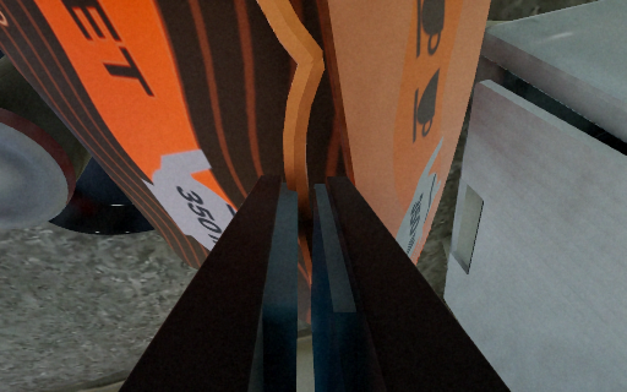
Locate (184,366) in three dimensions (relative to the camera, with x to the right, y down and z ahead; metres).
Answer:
(-0.008, 0.011, 0.022)

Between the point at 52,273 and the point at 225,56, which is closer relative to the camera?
the point at 225,56

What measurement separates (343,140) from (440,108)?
55 mm

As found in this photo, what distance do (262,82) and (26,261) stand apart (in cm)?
42.1

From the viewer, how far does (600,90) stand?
0.540 ft

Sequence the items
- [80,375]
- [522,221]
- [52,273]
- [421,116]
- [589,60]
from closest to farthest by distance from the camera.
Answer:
1. [421,116]
2. [589,60]
3. [522,221]
4. [52,273]
5. [80,375]

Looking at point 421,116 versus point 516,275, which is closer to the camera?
point 421,116

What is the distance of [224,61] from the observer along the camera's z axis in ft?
0.239

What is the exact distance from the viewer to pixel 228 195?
12.0 centimetres

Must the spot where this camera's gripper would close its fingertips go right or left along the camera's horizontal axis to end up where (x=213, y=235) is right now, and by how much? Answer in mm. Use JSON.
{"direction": "left", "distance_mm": 44}

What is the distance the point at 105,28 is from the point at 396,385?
10.0 cm

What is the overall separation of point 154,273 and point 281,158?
0.379 meters

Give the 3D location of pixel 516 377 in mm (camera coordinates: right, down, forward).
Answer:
(170, 153, 293)

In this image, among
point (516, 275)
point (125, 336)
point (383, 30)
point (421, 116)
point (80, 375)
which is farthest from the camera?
point (80, 375)

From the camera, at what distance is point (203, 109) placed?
90mm

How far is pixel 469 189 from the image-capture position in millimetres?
287

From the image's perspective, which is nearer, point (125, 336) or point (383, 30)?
point (383, 30)

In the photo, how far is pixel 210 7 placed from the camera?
64mm

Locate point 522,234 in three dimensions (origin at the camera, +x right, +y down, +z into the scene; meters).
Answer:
(0.137, 0.025, 0.229)

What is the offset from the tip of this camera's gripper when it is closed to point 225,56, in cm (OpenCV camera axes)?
(-1.6, -3.9, 0.1)

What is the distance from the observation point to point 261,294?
0.099 ft

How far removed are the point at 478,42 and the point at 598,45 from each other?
0.443 feet

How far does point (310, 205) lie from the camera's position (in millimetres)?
64

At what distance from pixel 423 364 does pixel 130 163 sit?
0.151m

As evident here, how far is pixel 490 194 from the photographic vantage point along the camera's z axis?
25.0cm

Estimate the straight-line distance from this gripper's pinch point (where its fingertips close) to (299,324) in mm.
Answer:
496

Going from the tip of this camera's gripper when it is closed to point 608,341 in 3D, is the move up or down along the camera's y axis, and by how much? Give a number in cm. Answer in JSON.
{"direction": "down", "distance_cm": 6.7}
